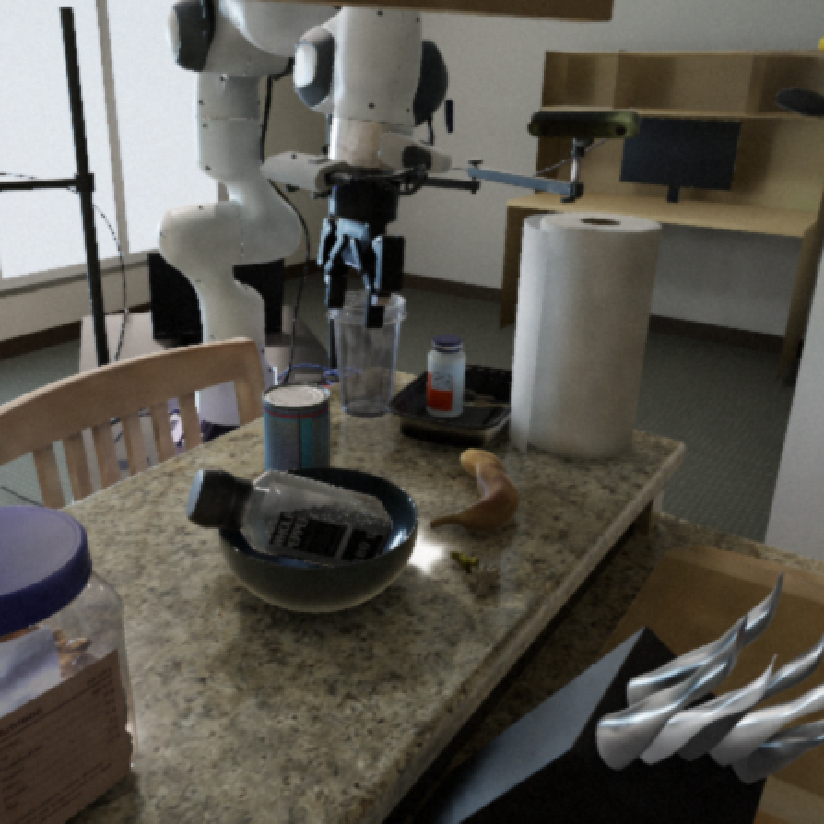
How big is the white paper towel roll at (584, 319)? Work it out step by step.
Real size ≈ 30.2 cm
Opposite edges: (574, 458), (593, 212)
Size in the image = √((593 - 574)² + (458 - 212)²) = 247 px
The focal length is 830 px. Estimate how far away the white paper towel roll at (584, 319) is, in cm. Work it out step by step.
Distance = focal length × real size / size in the image = 830 × 30.2 / 247 = 101.5 cm
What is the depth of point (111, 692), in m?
0.522
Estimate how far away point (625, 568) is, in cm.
100.7
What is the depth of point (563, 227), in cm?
95.4
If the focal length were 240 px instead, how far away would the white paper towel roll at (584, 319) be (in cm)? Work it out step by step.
Distance = focal length × real size / size in the image = 240 × 30.2 / 247 = 29.3 cm
